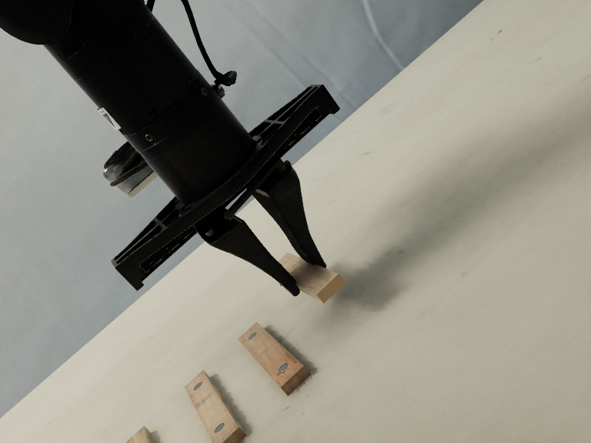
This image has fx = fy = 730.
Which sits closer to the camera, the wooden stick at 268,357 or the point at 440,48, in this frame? the wooden stick at 268,357
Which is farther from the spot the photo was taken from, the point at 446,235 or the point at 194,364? the point at 194,364
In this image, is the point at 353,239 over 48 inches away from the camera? nope
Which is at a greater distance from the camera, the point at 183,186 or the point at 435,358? the point at 183,186
